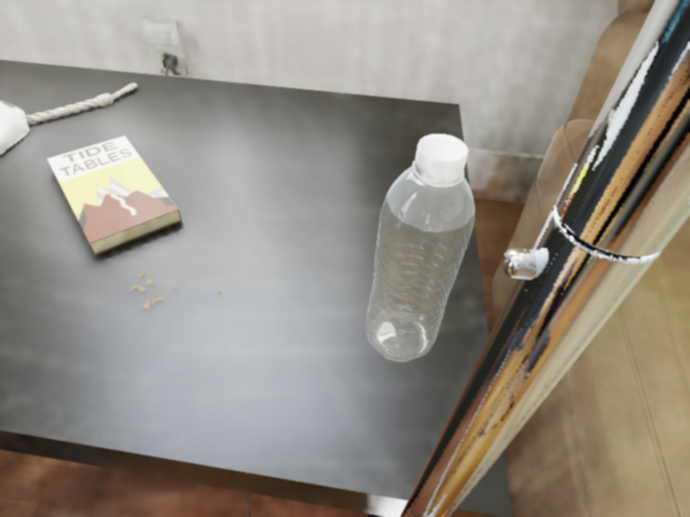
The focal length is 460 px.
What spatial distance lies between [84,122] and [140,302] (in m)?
0.347

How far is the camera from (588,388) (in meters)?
0.448

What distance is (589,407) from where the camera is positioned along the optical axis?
17.27 inches

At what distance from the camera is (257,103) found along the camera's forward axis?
680mm

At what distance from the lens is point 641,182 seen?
8.7 cm

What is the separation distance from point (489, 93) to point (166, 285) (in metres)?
0.906

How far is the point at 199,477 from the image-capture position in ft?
1.149

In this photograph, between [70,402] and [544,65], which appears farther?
[544,65]

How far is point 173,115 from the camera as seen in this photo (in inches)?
25.49

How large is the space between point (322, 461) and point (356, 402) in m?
0.053

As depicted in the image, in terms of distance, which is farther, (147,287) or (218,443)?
(147,287)

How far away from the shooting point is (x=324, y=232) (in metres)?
0.498

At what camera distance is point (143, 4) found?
1.005 m

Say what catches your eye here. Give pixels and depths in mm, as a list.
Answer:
- clear plastic water bottle (420,272): 302 mm
- rope (99,99): 650 mm
- soft cover book (104,201): 488 mm
- clothes rack (553,301): 115 mm

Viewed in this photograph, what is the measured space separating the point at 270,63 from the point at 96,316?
834 millimetres

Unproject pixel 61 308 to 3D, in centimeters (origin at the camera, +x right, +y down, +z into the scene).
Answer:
(-25.7, 4.5, 41.5)

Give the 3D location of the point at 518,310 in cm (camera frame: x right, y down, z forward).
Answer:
(4.9, 1.4, 12.8)

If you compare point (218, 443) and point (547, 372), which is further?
point (218, 443)
